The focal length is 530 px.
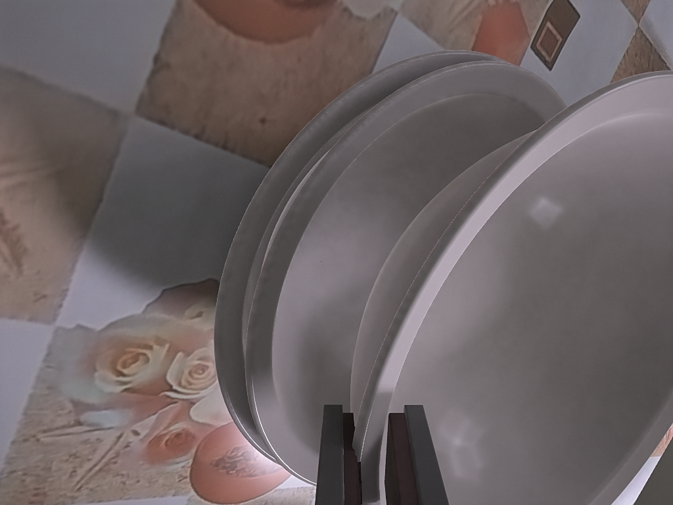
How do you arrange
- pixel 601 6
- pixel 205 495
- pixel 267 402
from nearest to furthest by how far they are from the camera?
1. pixel 267 402
2. pixel 205 495
3. pixel 601 6

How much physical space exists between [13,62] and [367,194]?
106mm

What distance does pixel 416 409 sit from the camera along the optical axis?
0.318ft

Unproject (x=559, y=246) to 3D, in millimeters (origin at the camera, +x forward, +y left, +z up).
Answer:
(166, -70, 2)

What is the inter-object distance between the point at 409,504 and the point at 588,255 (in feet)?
0.382

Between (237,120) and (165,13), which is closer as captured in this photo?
(165,13)

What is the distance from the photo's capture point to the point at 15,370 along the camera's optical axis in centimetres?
14.9

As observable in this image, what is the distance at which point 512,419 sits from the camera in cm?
17.2

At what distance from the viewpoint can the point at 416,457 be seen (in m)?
0.087

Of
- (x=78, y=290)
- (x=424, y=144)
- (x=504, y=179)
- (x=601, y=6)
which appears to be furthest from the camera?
(x=601, y=6)

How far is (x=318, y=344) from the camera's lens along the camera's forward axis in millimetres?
185

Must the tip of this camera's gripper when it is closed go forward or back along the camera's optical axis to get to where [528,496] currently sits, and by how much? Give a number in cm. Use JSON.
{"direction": "forward", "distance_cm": 5.8}

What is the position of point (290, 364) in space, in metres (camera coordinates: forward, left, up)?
(0.166, 0.015, -0.035)

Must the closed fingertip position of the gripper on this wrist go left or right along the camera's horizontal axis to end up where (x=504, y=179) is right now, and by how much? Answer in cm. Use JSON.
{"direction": "right", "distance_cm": 2.0}

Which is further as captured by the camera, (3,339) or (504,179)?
(3,339)

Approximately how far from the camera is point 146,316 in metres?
0.165

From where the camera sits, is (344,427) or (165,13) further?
(165,13)

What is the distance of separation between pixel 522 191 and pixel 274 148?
0.077 meters

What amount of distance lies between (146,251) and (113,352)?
0.113ft

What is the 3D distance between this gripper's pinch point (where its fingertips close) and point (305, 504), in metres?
0.165

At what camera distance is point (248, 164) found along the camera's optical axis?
0.166 meters

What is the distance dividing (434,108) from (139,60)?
0.265 feet

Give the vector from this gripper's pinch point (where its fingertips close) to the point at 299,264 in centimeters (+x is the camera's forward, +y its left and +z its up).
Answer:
(6.9, 1.9, 3.4)

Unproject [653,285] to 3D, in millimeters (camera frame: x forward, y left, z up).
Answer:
(164, -98, -10)

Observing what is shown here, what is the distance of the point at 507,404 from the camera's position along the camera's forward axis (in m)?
0.174

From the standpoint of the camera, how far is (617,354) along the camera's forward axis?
17.2 cm
